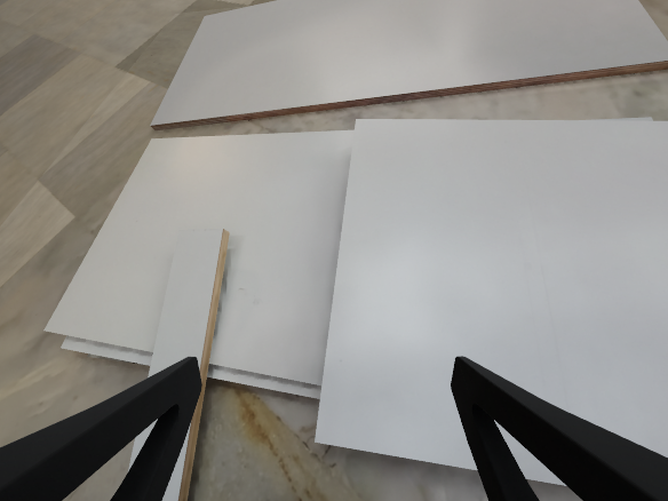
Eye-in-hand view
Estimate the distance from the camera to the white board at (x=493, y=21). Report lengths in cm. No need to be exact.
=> Approximately 75 centimetres.
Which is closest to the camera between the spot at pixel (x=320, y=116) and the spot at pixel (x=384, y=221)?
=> The spot at pixel (x=384, y=221).
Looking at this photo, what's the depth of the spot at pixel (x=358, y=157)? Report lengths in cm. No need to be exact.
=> Approximately 49 centimetres.
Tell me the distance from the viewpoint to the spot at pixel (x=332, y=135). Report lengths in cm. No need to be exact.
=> Approximately 63 centimetres.
